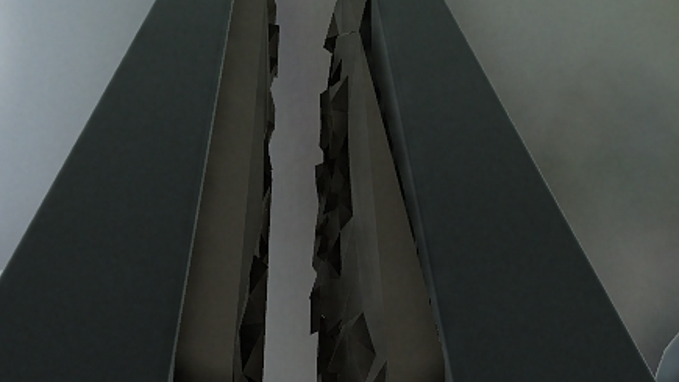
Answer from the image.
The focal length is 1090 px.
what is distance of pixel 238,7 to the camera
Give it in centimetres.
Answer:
6.8
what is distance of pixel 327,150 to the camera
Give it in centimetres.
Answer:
7.0
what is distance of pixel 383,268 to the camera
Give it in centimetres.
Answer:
4.2
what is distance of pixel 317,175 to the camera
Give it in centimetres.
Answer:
8.0
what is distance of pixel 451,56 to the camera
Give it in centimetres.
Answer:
6.1
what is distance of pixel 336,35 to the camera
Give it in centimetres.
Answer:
7.3
